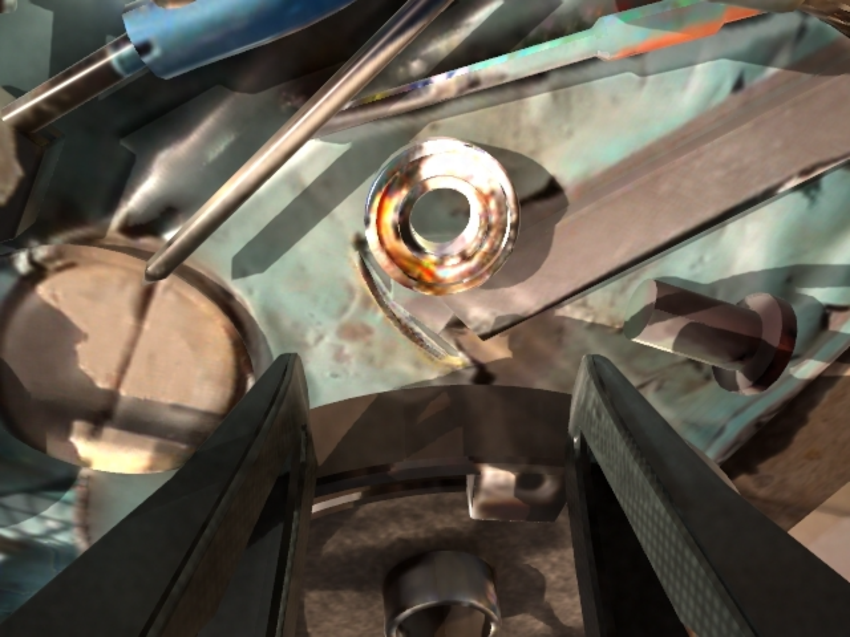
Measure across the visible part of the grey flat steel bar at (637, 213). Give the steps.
True size ≈ 2.1 cm
Edges: (620, 177), (657, 254)
Apparent size = √((657 − 620)² + (254 − 177)²) = 85 px
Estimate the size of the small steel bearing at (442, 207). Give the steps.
True size ≈ 3.4 cm
Edges: (442, 137), (442, 295)
Apparent size = 295 − 137 = 158 px
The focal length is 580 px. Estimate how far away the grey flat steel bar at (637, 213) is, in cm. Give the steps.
Distance from the camera = focal length × true size / apparent size = 580 × 2.1 / 85 = 14.3 cm
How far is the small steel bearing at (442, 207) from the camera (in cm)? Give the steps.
Distance from the camera = focal length × true size / apparent size = 580 × 3.4 / 158 = 12.5 cm
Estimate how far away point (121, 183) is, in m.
0.13
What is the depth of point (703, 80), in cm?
12.4
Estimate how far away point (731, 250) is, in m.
0.15
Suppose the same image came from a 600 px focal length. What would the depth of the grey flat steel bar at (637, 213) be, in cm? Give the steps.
Distance from the camera = focal length × true size / apparent size = 600 × 2.1 / 85 = 14.8 cm
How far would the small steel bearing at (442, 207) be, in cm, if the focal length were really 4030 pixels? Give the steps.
Distance from the camera = focal length × true size / apparent size = 4030 × 3.4 / 158 = 86.7 cm
